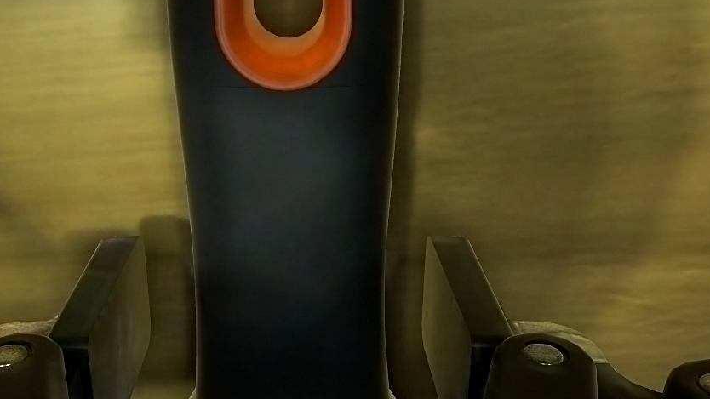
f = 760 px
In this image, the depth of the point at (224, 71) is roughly 108 mm.
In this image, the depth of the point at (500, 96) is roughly 139 mm.
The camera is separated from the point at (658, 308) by 156 mm.
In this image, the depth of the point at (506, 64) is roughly 137 mm.
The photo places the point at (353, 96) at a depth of 110 mm.
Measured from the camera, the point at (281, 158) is 111 mm away.
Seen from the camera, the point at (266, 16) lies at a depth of 132 mm.
